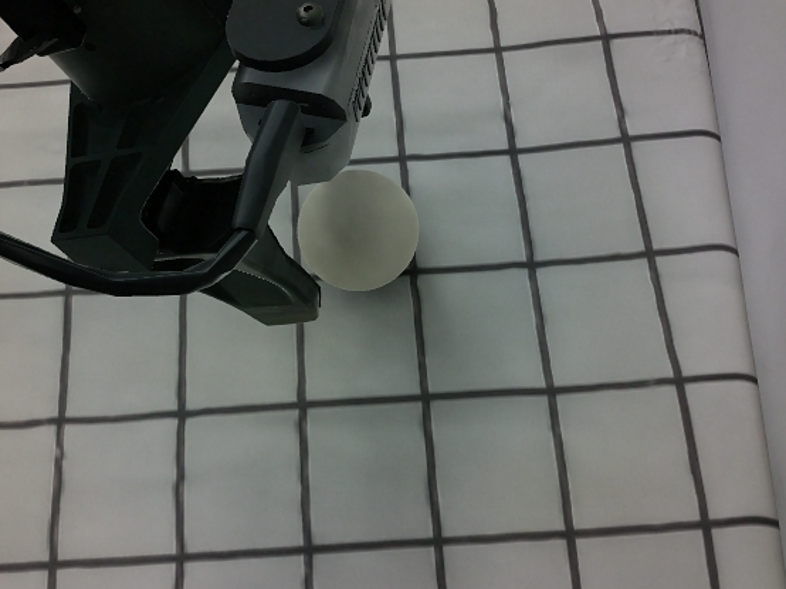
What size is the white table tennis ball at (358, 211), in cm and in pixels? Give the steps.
Physical size ≈ 4.0 cm
Endpoints: (358, 168), (358, 290)
Apparent size = 290 − 168 = 122 px
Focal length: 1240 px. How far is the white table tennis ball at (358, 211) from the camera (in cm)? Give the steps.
Depth = focal length × physical size / apparent size = 1240 × 4.0 / 122 = 40.7 cm
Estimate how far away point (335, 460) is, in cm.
39.2
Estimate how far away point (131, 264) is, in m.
0.313
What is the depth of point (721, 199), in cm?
43.0
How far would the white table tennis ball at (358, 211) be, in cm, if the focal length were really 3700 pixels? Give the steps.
Depth = focal length × physical size / apparent size = 3700 × 4.0 / 122 = 121.3 cm
